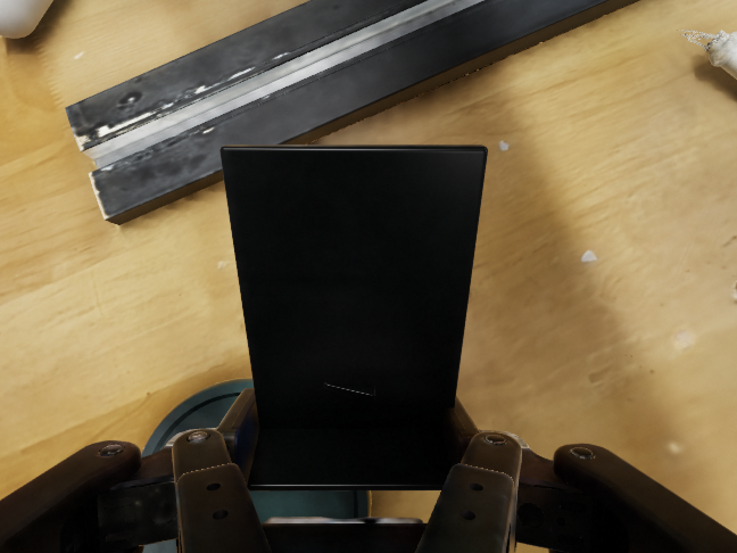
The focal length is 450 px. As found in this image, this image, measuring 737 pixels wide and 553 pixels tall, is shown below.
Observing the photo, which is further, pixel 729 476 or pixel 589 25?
pixel 589 25

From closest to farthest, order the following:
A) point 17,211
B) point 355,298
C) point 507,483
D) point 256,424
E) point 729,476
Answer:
point 507,483, point 355,298, point 256,424, point 729,476, point 17,211

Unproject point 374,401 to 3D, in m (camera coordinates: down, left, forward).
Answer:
(0.037, -0.002, 0.133)

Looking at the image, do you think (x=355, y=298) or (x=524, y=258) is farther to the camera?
(x=524, y=258)

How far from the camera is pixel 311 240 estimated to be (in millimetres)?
108

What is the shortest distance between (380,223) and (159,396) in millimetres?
180

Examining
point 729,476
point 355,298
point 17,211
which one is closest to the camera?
point 355,298

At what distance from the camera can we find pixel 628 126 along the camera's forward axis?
24.0 centimetres

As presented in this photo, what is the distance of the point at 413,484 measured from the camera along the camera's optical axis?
0.121m

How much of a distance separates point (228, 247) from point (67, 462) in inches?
6.03

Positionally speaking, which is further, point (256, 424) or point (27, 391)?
point (27, 391)

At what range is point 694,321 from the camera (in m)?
0.225

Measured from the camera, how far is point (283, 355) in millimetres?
124

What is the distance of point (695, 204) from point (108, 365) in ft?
1.033

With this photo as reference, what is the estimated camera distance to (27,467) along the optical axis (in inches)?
8.82

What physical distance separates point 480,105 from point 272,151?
0.179 meters

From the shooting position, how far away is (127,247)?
238mm

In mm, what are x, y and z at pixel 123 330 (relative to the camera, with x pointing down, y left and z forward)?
(29, 131, 232)

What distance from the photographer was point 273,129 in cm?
22.9

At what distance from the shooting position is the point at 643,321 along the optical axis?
226 millimetres

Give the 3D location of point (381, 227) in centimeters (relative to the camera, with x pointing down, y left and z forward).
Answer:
(-1.2, -0.3, 10.7)

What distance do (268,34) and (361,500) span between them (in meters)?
0.239

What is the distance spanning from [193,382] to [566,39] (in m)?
0.272
